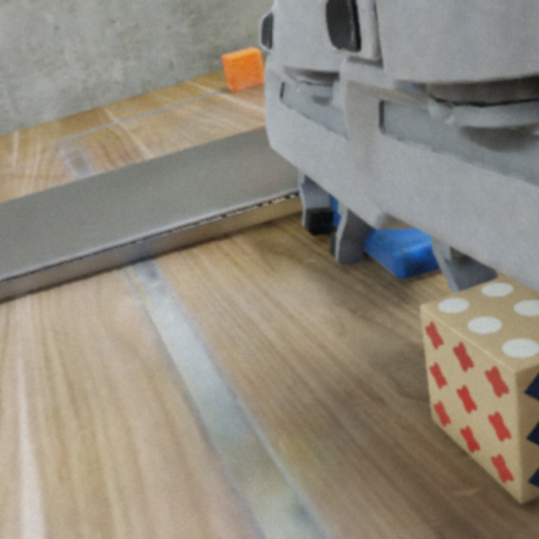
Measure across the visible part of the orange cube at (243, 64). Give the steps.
Actual span ≈ 6.3 cm
Opposite edges: (240, 50), (248, 88)
Span in pixels = √((248 − 240)² + (88 − 50)²) = 39 px
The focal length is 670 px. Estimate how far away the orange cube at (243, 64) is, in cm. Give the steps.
Distance = focal length × actual span / span in pixels = 670 × 6.3 / 39 = 108.2 cm
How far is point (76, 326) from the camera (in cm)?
44.9
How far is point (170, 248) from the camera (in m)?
0.52
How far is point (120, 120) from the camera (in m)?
1.10
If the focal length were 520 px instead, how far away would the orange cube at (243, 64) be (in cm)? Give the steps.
Distance = focal length × actual span / span in pixels = 520 × 6.3 / 39 = 84.0 cm
